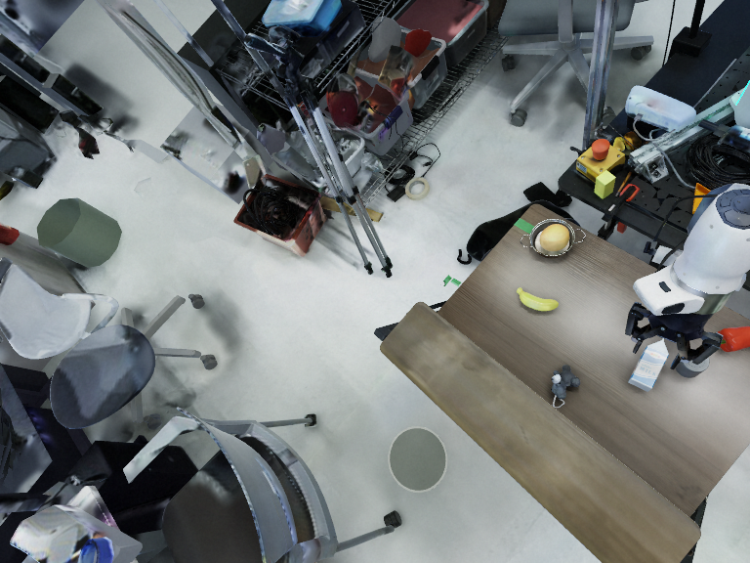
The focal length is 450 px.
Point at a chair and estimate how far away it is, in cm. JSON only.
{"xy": [104, 380], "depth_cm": 170.6}
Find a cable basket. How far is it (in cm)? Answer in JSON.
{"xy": [280, 211], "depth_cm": 213.4}
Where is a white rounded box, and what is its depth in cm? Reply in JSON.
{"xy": [667, 113], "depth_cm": 98.3}
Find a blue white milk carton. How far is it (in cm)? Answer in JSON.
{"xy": [649, 363], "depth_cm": 88.4}
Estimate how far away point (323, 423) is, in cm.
187.8
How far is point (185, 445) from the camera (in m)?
2.083
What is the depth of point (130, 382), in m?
1.662
